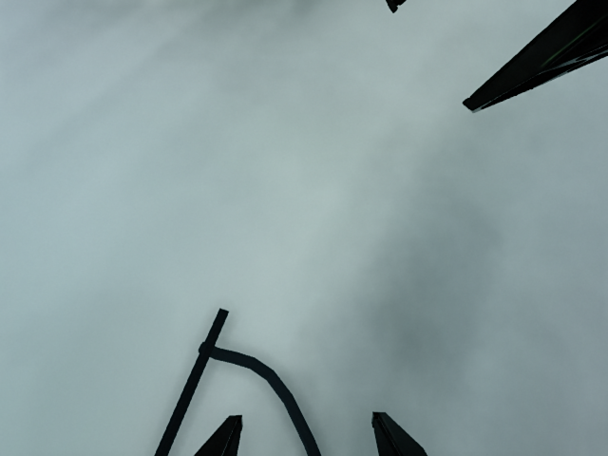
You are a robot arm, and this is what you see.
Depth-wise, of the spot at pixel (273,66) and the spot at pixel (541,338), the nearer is the spot at pixel (541,338).
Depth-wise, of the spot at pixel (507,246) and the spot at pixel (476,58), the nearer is the spot at pixel (507,246).
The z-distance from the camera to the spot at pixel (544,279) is fourteen centimetres.
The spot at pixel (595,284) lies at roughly thirteen centimetres from the camera.
